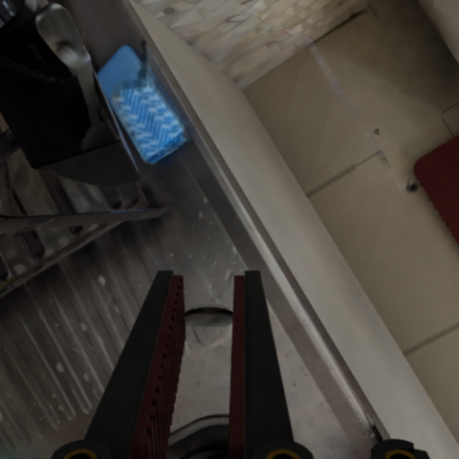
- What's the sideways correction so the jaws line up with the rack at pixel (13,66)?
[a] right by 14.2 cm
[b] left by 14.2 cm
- b
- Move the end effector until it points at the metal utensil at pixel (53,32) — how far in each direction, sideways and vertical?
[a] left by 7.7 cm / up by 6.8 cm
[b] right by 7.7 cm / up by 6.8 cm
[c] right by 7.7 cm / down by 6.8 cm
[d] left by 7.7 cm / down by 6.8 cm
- a
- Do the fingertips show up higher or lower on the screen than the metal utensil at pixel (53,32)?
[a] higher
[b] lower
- b
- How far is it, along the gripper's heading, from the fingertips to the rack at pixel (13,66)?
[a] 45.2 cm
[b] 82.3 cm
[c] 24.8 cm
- c
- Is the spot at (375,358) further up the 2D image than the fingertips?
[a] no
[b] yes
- a
